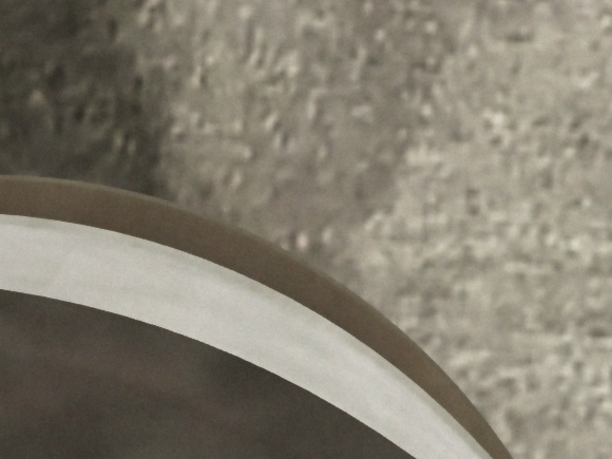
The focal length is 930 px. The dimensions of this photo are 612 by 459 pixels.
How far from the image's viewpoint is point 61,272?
0.073m

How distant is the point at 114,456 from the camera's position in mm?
71

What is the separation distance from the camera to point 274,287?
0.112m

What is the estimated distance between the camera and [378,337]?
0.376ft

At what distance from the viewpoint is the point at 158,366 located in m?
0.067

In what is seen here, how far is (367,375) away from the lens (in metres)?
0.086

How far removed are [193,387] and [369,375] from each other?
0.077 ft

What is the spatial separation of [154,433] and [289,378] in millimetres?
11

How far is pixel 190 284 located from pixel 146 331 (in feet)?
0.055

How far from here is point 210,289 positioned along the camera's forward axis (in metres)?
0.084

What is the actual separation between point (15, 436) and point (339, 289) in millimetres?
52

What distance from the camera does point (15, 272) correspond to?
70mm

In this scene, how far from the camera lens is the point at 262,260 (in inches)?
4.42

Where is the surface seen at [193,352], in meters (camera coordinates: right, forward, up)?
(-0.008, 0.067, -0.009)

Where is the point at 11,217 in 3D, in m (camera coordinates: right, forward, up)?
(-0.029, 0.088, 0.001)

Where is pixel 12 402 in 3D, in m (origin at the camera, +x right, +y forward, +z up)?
(-0.022, 0.068, -0.013)
